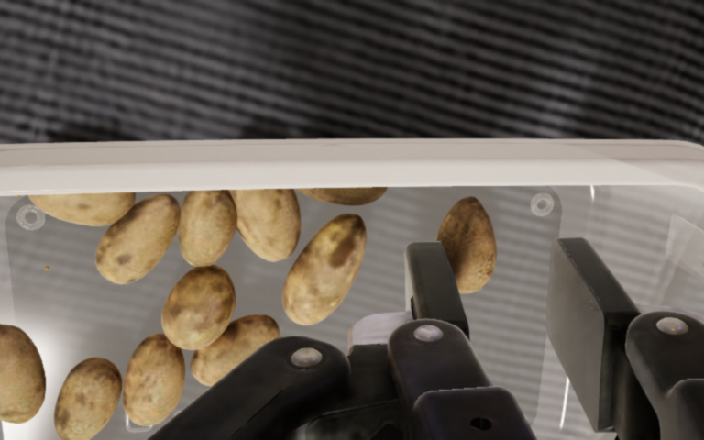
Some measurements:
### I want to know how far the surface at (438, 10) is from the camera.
The depth of the surface at (438, 10) is 16.6 cm.

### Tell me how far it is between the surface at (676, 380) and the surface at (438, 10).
As the crow flies, the surface at (676, 380) to the surface at (438, 10) is 8.8 cm.

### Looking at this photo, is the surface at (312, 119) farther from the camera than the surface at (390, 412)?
yep

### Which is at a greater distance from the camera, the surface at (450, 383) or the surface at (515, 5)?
For the surface at (450, 383) versus the surface at (515, 5), the deeper object is the surface at (515, 5).

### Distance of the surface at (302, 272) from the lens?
The distance between the lens and the surface at (302, 272) is 16.9 cm.

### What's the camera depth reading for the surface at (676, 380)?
The distance between the lens and the surface at (676, 380) is 11.0 cm.

